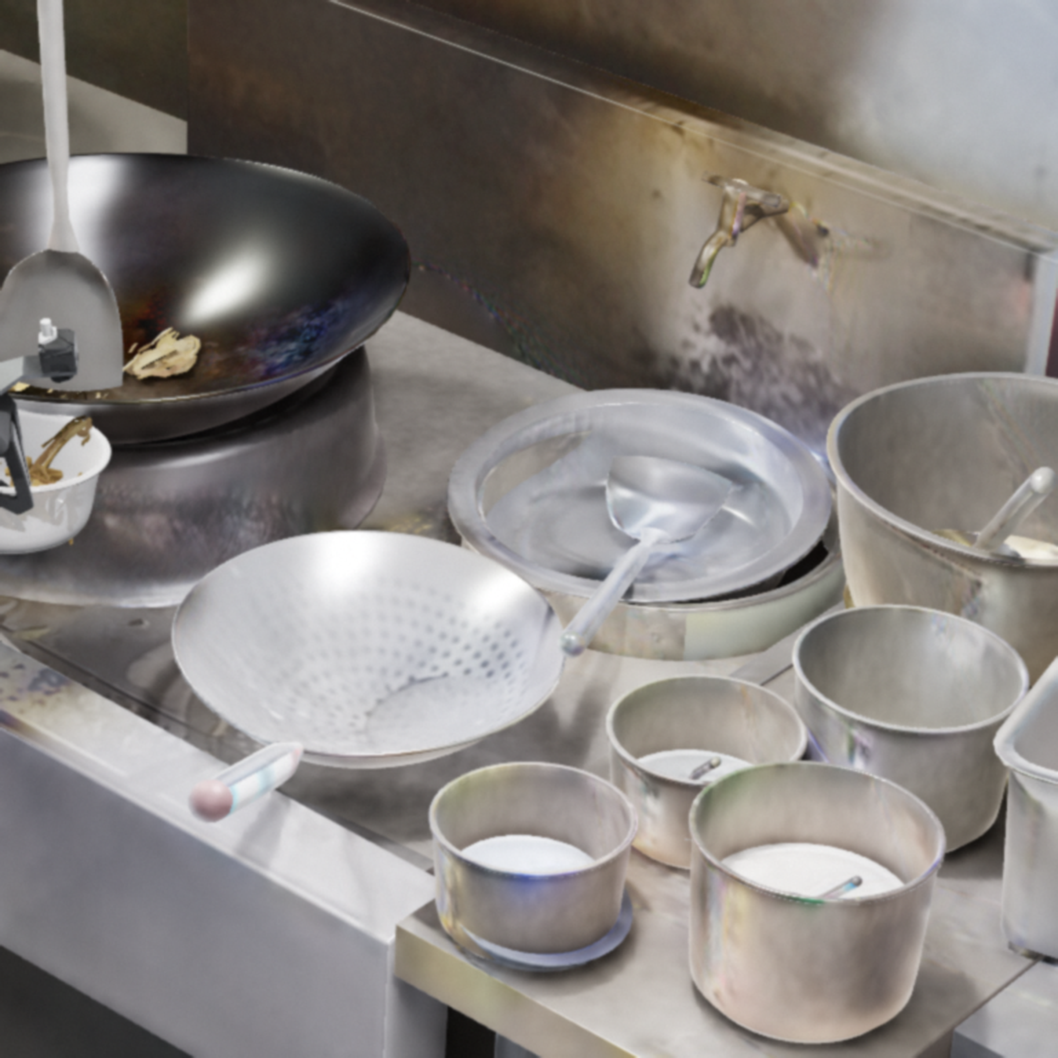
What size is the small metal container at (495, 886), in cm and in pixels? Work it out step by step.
Physical span ≈ 12.3 cm
Opposite edges: (434, 867), (626, 867)
Apparent span = 626 - 434 = 192 px
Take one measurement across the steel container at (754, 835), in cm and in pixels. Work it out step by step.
Physical span ≈ 18.7 cm
Opposite edges: (817, 762), (817, 1042)
Apparent span = 1042 - 762 = 280 px
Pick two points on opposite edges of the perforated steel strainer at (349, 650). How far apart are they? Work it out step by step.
Physical span ≈ 27.1 cm
Opposite edges: (197, 695), (543, 595)
Apparent span = sqrt((543 - 197)^2 + (695 - 595)^2) = 360 px
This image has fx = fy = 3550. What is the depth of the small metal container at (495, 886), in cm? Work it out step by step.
Depth = focal length * physical span / apparent span = 3550 * 12.3 / 192 = 227.4 cm
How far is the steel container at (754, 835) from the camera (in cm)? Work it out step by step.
Depth = focal length * physical span / apparent span = 3550 * 18.7 / 280 = 237.1 cm
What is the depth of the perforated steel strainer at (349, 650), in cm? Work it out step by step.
Depth = focal length * physical span / apparent span = 3550 * 27.1 / 360 = 267.2 cm
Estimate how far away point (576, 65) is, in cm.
297.0
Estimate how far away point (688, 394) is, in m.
2.924
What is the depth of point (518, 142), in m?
3.015
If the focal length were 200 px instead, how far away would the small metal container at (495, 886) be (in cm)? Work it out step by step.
Depth = focal length * physical span / apparent span = 200 * 12.3 / 192 = 12.8 cm
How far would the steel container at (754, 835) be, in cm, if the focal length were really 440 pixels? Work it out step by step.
Depth = focal length * physical span / apparent span = 440 * 18.7 / 280 = 29.4 cm
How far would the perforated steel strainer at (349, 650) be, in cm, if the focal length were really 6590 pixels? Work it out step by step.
Depth = focal length * physical span / apparent span = 6590 * 27.1 / 360 = 496.1 cm
